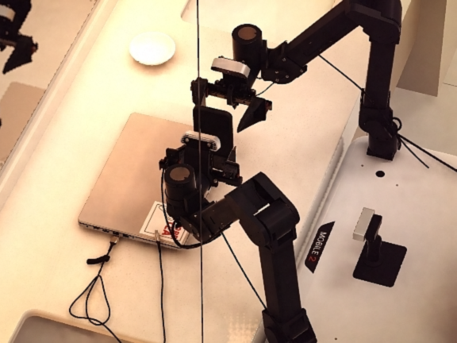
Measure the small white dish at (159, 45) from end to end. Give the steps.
Actual span: about 9.9 cm
Edges: (129, 48), (175, 48)
Span in the image = 175 - 129 = 46 px
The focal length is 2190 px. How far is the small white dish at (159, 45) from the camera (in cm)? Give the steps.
Distance = focal length * actual span / span in the image = 2190 * 9.9 / 46 = 471.3 cm
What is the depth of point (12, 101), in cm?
394.3
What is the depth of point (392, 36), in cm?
432.5
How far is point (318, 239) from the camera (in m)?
4.454
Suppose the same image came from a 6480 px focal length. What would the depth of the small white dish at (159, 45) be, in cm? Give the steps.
Distance = focal length * actual span / span in the image = 6480 * 9.9 / 46 = 1394.6 cm
